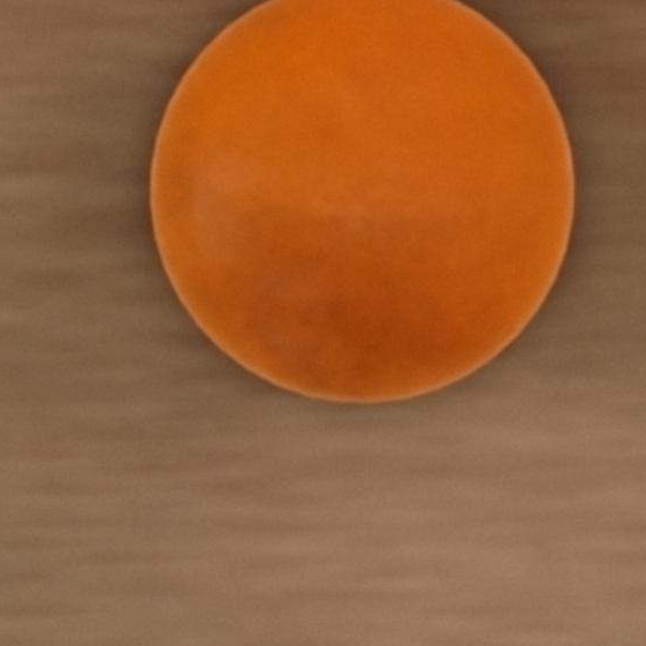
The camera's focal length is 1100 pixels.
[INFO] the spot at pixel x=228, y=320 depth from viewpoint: 12 cm
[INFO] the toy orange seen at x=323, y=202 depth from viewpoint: 11 cm
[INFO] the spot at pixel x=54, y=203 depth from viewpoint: 16 cm
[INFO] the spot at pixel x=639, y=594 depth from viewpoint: 16 cm
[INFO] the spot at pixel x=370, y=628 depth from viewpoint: 16 cm
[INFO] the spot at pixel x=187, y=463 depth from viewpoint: 16 cm
